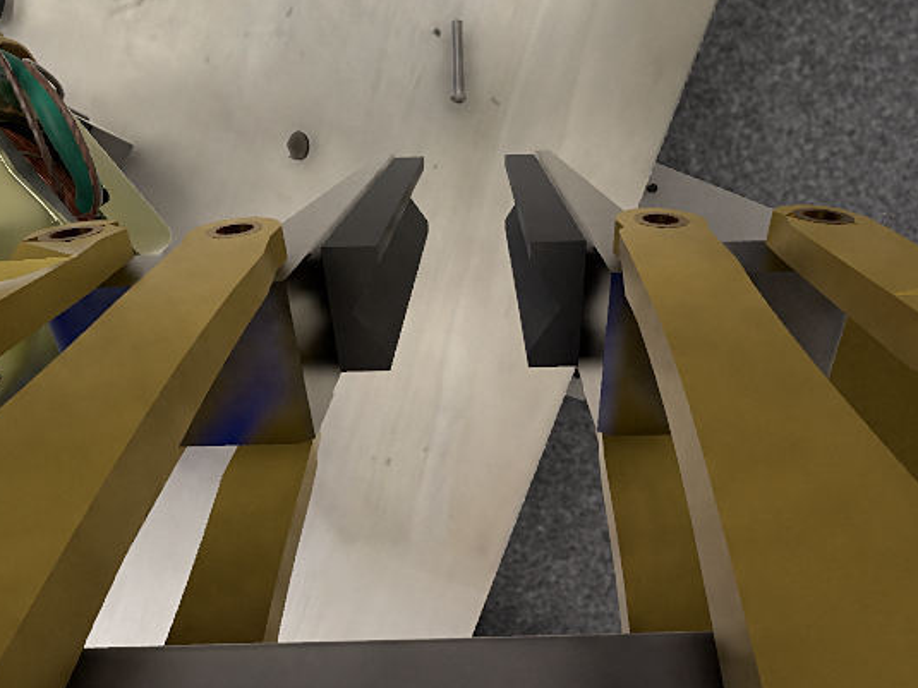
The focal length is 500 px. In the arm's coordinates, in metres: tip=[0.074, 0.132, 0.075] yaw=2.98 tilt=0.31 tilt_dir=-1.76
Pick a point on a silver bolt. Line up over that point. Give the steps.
Silver bolt: pixel (455, 40)
Going straight down, the gripper lands at: (468, 204)
Offset right in the picture ≈ -0.002 m
Offset up in the picture ≈ 0.055 m
Picture right, in the arm's axes = (cos(yaw), sin(yaw)) = (cos(2.98), sin(2.98)) = (-0.987, 0.161)
Picture up, in the arm's axes = (-sin(yaw), cos(yaw)) = (-0.161, -0.987)
Move = offset right × picture right + offset up × picture up = -0.002 × (-0.987, 0.161) + 0.055 × (-0.161, -0.987) = (-0.007, -0.055) m
Target = tip + move = (0.074, 0.132) + (-0.007, -0.055) = (0.067, 0.077) m
Length of the move = √((-0.007)² + (-0.055)²) = 0.055 m
Lined up before the move (within 0.02 m)? 0.055 ≥ 0.02, so no
